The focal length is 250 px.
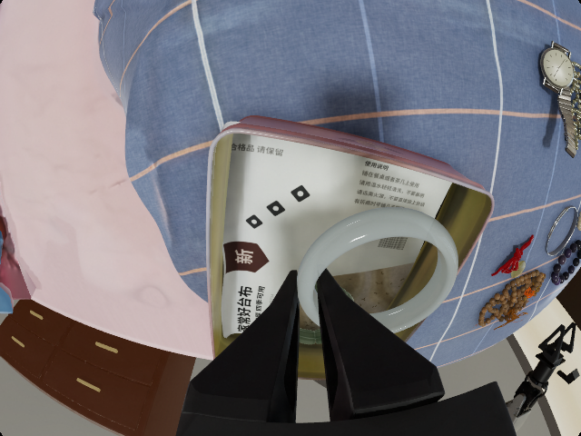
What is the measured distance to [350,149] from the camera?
3.76 inches

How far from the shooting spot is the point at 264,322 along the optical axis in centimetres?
6.9

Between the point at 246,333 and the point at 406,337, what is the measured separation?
0.525 ft

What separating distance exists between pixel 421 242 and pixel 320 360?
0.15 meters

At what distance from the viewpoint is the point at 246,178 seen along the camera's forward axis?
0.486 feet

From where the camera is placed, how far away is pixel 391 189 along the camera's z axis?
5.90 inches

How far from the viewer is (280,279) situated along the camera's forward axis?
190 millimetres

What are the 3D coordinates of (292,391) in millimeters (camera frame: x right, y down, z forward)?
(1, 68, 81)

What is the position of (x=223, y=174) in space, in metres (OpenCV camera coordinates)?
(-0.036, -0.023, 0.130)

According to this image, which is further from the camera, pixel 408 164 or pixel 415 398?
pixel 408 164

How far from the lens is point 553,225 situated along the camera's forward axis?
0.16 metres

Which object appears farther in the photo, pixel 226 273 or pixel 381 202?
pixel 226 273

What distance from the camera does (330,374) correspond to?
0.08 metres

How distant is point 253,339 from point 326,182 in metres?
0.11

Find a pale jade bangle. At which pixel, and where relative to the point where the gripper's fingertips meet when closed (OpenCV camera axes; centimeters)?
(332, 238), offset (0.7, -2.0, -2.6)

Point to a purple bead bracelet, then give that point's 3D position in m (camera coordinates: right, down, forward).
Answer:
(567, 252), at (0.361, 0.045, 0.174)

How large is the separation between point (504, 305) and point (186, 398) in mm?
330

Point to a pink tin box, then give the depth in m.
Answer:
(463, 217), 0.133 m

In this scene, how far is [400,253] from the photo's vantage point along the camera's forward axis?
0.18 m

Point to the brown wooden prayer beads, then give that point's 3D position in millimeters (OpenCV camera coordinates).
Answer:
(505, 297), at (256, 95, 208)

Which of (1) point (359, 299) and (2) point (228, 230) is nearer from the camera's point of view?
(2) point (228, 230)
